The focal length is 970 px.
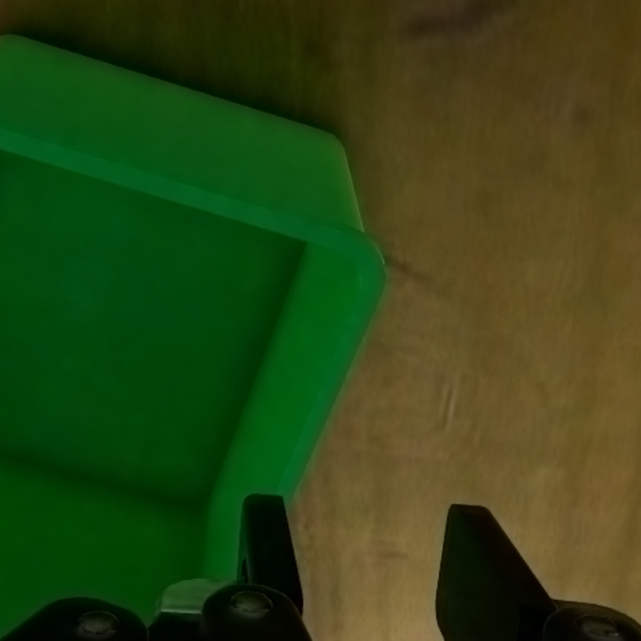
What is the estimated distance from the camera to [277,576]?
5.12 inches

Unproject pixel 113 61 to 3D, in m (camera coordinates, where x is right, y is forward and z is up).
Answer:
(-0.053, 0.242, 0.065)

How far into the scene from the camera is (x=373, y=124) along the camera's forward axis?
25.3cm

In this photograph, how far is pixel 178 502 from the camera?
0.31 m

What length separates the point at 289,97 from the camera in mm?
249

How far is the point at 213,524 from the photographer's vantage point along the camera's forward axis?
28.7 cm

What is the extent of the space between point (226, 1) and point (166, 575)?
16.2 cm

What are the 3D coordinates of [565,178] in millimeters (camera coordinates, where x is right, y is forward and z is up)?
(63, 262, 37)

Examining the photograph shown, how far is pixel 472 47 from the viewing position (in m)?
0.24

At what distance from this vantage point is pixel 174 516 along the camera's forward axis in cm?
30.4

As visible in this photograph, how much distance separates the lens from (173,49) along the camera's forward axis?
0.24 m

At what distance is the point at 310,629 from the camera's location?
0.34 metres

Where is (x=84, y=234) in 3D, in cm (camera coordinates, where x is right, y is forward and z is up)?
(-6.5, 26.2, 2.4)

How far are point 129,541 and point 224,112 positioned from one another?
0.13 meters

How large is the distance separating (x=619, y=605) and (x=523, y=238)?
0.471ft
